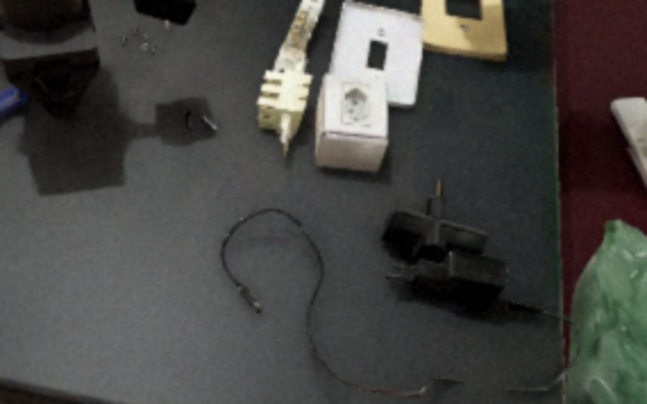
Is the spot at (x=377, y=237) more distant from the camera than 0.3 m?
yes

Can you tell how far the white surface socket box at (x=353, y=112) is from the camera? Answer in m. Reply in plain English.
Along the camera's viewing axis, the white surface socket box at (x=353, y=112) is 0.635 m out.

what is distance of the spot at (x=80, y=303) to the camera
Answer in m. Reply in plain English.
The spot at (x=80, y=303) is at a depth of 0.531 m.

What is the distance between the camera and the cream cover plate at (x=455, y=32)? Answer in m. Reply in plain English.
In this image, the depth of the cream cover plate at (x=455, y=32) is roughly 0.747 m.

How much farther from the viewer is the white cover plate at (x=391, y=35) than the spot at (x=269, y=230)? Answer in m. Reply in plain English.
The front-to-back separation from the spot at (x=269, y=230) back to the white cover plate at (x=391, y=35) is 0.145 m.

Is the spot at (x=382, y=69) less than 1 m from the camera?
yes

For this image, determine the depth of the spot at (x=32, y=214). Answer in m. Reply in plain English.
The z-distance from the camera to the spot at (x=32, y=214) is 0.568 m.

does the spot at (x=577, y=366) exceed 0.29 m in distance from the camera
yes

